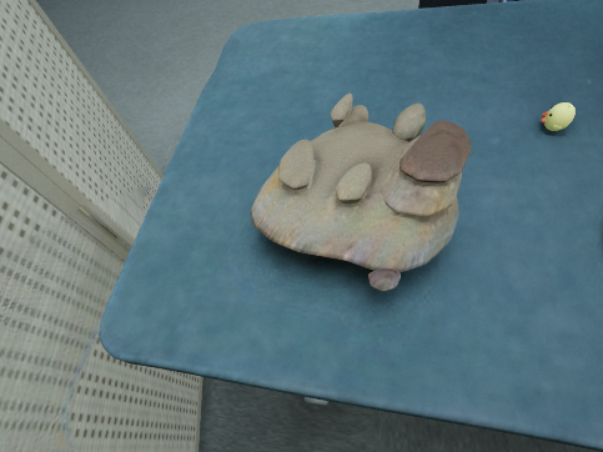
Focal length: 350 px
- The brown plush capybara @ [356, 201] or the yellow toy bird @ [554, 121]: which one is nearer the camera?
- the brown plush capybara
- Let me know the depth of the surface at [370, 192].
- about 14.6 in
- I'd like the distance from the camera to the surface at [428, 200].
- about 13.7 in
- Range to the surface at [131, 418]?
- about 26.2 in
- How far away from the viewer does the surface at [557, 137] sit?
- about 19.4 in
- Can you tell if the surface at [257, 95] is more than 20 in away from the camera?
- yes
- What's the distance to the surface at [29, 11] from the camera position?
- about 28.2 in
